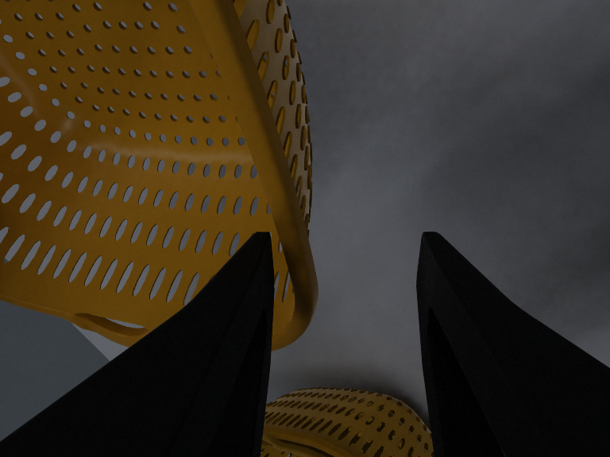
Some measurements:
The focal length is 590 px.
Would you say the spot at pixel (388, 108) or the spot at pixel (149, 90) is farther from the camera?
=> The spot at pixel (388, 108)
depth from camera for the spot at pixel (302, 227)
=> ~0.105m
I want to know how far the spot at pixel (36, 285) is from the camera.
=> ~0.180m
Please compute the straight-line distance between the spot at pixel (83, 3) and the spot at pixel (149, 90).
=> ~0.028m
